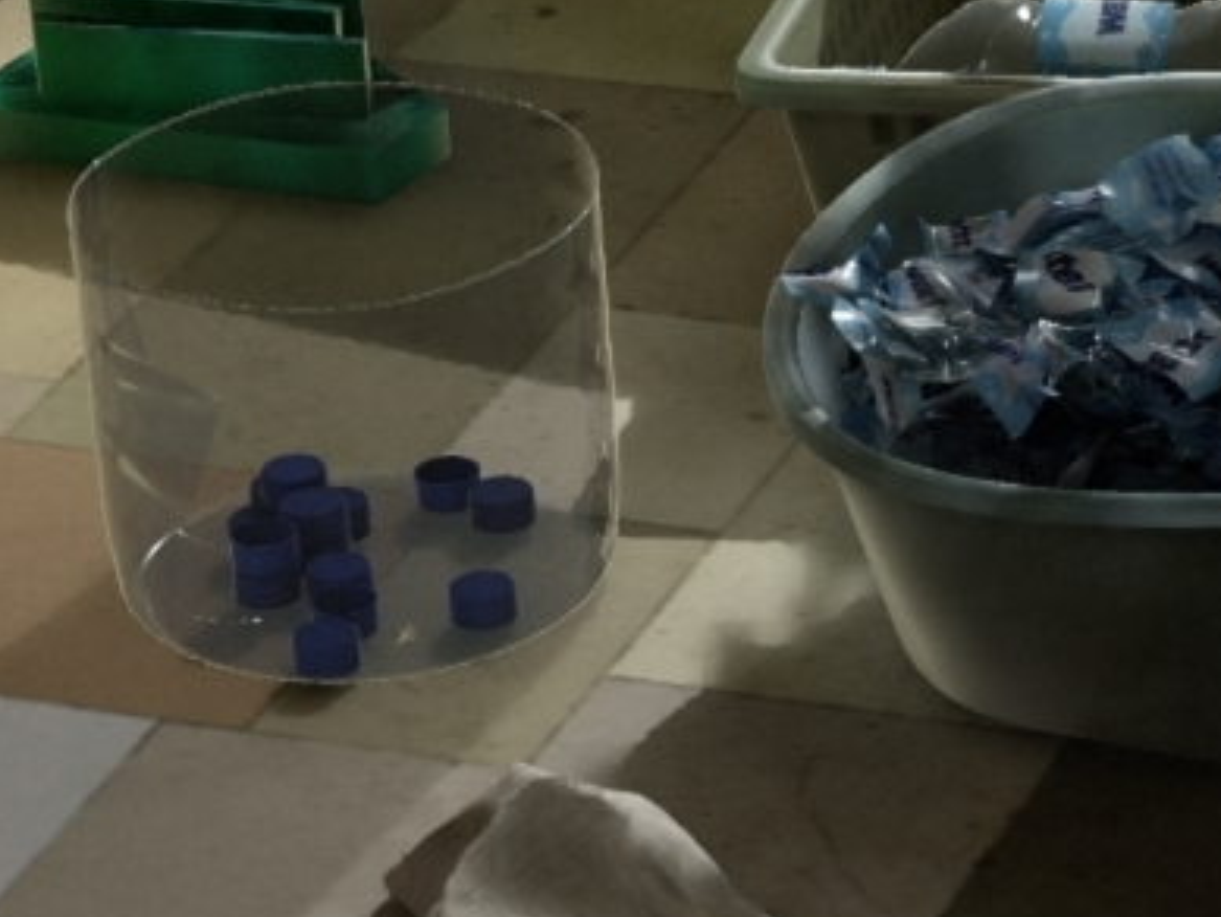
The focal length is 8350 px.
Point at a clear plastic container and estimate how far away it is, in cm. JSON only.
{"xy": [334, 469], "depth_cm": 356.4}
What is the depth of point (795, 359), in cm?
357.7
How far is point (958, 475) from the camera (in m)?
3.490
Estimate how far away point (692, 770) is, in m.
3.549
